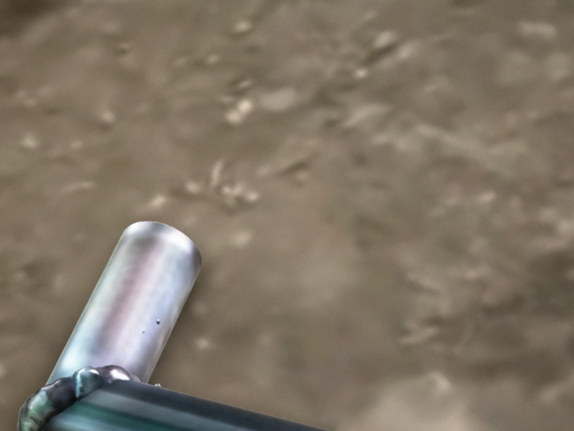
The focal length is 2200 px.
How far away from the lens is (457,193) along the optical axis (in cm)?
51.3

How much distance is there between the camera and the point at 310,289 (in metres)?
0.500

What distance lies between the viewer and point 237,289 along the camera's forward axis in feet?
1.640

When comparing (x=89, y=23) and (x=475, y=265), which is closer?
(x=475, y=265)

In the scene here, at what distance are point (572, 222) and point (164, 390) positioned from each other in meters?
0.106

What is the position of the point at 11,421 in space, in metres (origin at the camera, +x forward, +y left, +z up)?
(0.483, 0.061, -0.045)

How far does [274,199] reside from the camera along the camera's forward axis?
1.689 feet

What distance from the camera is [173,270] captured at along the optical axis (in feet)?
1.590

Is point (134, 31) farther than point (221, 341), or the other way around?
point (134, 31)

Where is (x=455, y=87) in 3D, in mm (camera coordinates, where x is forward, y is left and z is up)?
(529, -40, 31)

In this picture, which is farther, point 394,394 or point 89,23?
point 89,23

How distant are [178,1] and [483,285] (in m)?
0.119

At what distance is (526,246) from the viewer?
1.645 ft

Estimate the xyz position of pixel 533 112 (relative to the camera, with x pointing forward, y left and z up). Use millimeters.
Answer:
(522, -58, 24)

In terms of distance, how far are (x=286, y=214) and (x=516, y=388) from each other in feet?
0.230

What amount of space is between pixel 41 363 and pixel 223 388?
0.043m

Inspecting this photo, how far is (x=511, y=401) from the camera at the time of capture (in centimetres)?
47.9

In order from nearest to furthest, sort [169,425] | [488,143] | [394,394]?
[169,425]
[394,394]
[488,143]

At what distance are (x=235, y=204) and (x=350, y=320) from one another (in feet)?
0.138

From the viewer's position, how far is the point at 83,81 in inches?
21.57

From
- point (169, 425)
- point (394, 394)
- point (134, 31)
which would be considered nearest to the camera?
point (169, 425)

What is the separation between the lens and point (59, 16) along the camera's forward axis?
567 millimetres

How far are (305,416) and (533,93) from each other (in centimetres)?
10.3
